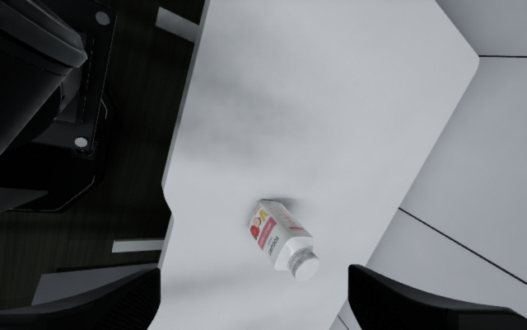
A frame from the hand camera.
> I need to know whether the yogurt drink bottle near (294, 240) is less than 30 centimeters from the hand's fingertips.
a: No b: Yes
b
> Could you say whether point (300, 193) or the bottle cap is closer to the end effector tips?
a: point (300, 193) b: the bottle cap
b
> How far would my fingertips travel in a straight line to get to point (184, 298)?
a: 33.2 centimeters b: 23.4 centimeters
a
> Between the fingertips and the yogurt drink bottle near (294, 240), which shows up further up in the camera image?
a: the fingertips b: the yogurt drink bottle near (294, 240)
b
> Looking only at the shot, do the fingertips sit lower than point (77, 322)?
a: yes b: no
b
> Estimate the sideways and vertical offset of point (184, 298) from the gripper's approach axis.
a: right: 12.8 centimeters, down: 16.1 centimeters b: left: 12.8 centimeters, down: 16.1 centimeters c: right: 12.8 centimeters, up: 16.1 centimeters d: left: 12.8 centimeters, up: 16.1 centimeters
b
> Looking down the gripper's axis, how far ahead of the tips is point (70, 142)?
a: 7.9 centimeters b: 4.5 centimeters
a
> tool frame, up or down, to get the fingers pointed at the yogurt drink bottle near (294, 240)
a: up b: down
b
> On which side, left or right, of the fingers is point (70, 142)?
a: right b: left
b
